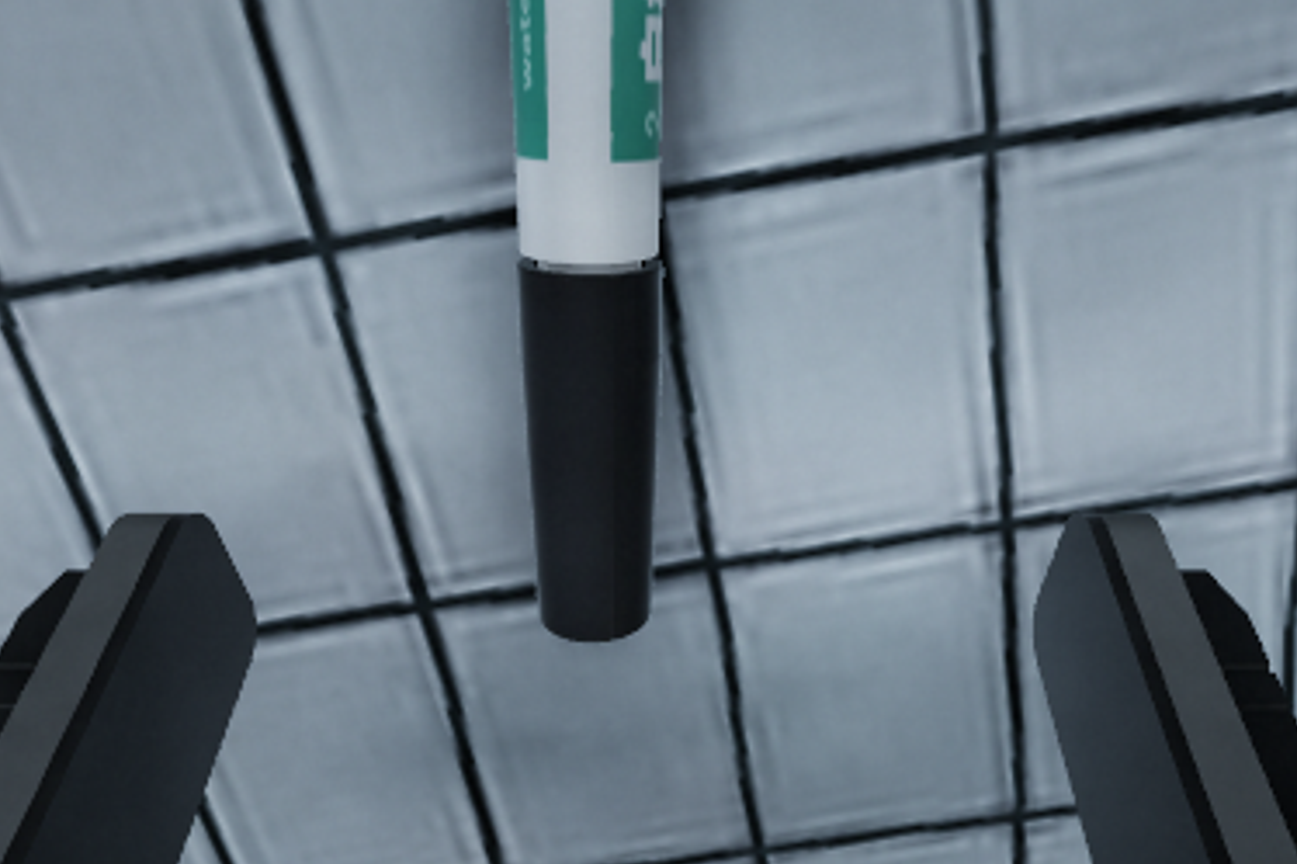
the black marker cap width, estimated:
1.4 centimeters
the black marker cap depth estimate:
11.0 centimeters
